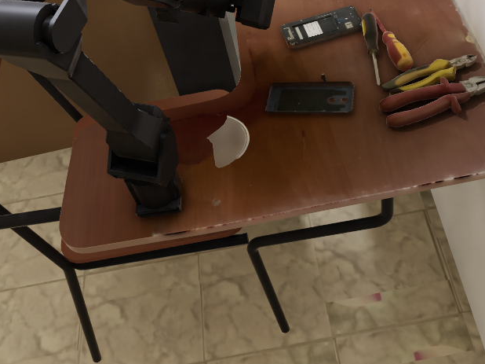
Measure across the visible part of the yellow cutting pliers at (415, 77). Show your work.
True size: about 15.8 cm
Edges: (381, 87), (475, 61)
Size in the image = sqrt((475 - 381)^2 + (87 - 61)^2) = 98 px
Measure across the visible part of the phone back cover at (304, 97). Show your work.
True size: about 14.1 cm
Edges: (267, 97), (353, 97)
Size in the image = 353 - 267 = 86 px
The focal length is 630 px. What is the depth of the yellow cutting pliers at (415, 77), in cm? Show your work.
Depth = focal length * true size / size in the image = 630 * 15.8 / 98 = 101.6 cm
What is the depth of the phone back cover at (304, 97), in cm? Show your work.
Depth = focal length * true size / size in the image = 630 * 14.1 / 86 = 103.3 cm
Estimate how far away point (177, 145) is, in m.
1.007
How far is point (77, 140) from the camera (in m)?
1.044
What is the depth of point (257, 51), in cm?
112.0
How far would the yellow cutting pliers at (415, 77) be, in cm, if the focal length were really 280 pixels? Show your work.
Depth = focal length * true size / size in the image = 280 * 15.8 / 98 = 45.1 cm
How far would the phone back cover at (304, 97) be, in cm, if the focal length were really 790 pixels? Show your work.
Depth = focal length * true size / size in the image = 790 * 14.1 / 86 = 129.5 cm
